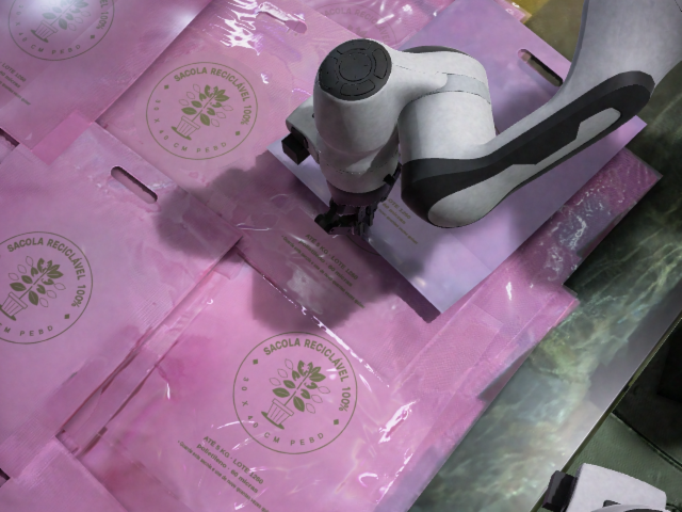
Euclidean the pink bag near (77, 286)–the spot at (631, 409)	4 feet
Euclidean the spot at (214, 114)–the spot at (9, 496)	2 feet
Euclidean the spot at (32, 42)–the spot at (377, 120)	2 feet
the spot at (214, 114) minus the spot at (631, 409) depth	-2 feet
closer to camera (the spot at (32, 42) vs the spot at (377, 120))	the spot at (377, 120)
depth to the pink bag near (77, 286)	4 feet
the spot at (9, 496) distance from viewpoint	4 feet
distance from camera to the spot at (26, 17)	5 feet
